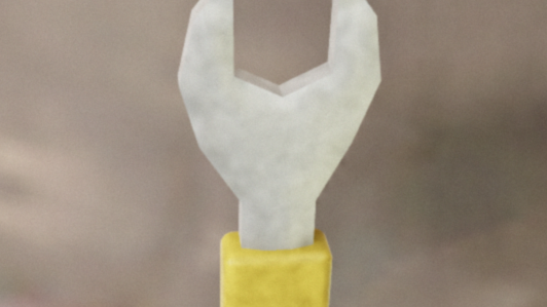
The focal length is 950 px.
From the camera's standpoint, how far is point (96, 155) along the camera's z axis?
6.70 inches

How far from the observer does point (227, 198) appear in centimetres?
17.6

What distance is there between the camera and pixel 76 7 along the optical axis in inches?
6.17

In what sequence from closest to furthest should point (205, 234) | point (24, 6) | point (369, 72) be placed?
point (369, 72) < point (24, 6) < point (205, 234)

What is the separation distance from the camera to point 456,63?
16.5cm

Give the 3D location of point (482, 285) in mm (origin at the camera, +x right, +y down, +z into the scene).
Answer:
(41, 26, 188)

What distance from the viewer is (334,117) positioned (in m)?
0.098

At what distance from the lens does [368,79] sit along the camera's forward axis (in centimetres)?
9.6

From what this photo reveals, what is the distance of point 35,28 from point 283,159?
7.5 centimetres

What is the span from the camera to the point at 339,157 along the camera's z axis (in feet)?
0.330

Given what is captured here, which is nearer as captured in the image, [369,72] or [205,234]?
[369,72]

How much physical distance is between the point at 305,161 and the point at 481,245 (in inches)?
3.66

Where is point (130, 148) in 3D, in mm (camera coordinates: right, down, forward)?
(-26, -1, 170)

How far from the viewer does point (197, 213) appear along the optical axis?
6.97 inches

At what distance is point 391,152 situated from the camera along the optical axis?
0.567 ft

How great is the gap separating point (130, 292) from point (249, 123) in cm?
9.7

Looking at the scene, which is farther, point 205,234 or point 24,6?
point 205,234

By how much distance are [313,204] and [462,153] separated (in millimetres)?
77

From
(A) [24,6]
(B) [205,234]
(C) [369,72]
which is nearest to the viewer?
(C) [369,72]

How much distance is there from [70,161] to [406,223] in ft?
0.209

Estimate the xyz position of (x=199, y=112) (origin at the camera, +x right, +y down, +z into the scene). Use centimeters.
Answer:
(-0.7, -0.4, 9.5)
